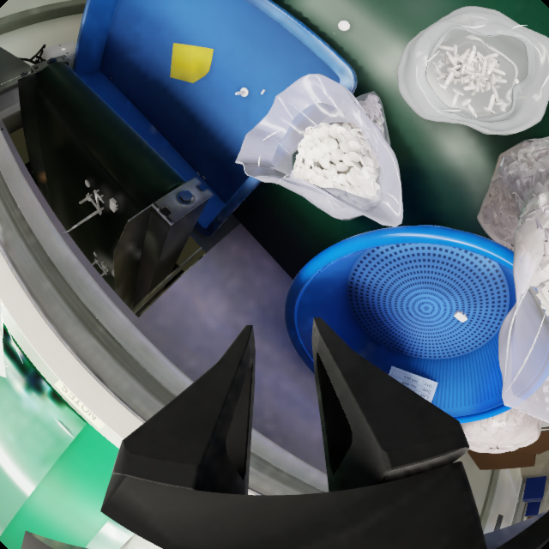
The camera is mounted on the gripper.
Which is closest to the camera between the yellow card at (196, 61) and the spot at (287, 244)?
The yellow card at (196, 61)
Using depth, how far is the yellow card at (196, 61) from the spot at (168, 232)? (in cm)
29.9 cm
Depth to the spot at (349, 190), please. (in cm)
25.1 cm
